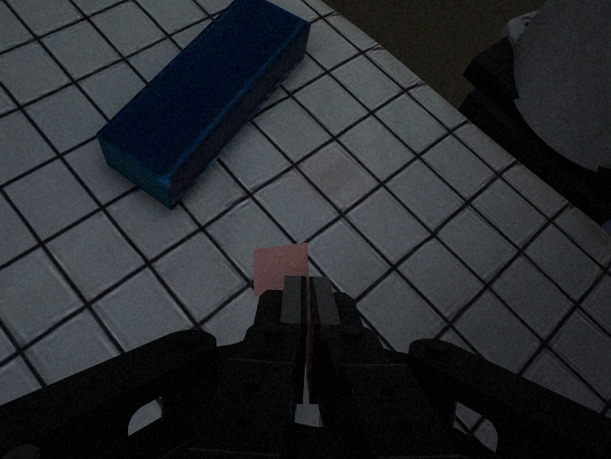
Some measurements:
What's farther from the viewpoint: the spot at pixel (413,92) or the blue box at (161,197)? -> the spot at pixel (413,92)
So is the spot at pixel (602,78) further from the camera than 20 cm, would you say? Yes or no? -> yes
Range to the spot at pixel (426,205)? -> 32.8 cm
